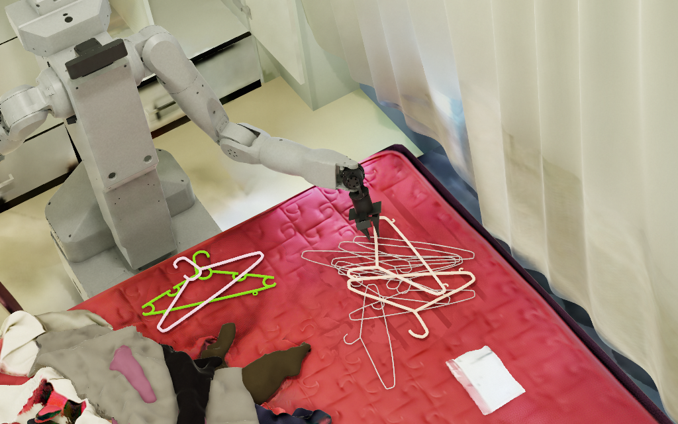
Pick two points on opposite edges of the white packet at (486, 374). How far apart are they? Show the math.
Actual size: about 13.5 cm
Endpoints: (466, 391), (502, 363)
Apparent size = sqrt((502 - 466)^2 + (391 - 363)^2) = 46 px
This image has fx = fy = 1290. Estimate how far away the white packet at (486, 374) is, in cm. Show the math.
Distance from the camera = focal length * actual size / apparent size = 1290 * 13.5 / 46 = 378.6 cm
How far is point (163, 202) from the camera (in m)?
4.173
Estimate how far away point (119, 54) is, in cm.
358.7
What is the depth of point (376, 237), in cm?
400.0
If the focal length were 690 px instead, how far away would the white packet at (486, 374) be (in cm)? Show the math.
Distance from the camera = focal length * actual size / apparent size = 690 * 13.5 / 46 = 202.5 cm
